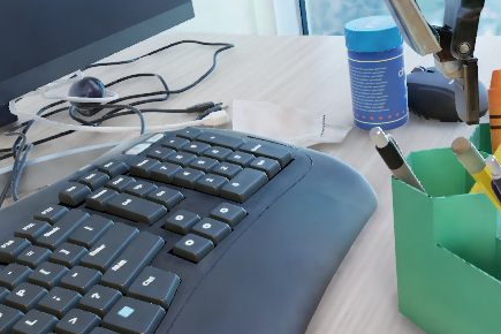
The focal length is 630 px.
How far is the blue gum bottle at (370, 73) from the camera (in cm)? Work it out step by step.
Real size ≈ 5.0 cm
Opposite edges: (349, 76), (405, 70)
Size in the image = √((405 − 349)² + (76 − 70)²) = 56 px
Depth = focal length × real size ÷ size in the image = 630 × 5.0 ÷ 56 = 56.2 cm
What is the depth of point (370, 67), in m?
0.558
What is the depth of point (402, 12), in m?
0.319
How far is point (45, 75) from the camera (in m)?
0.531
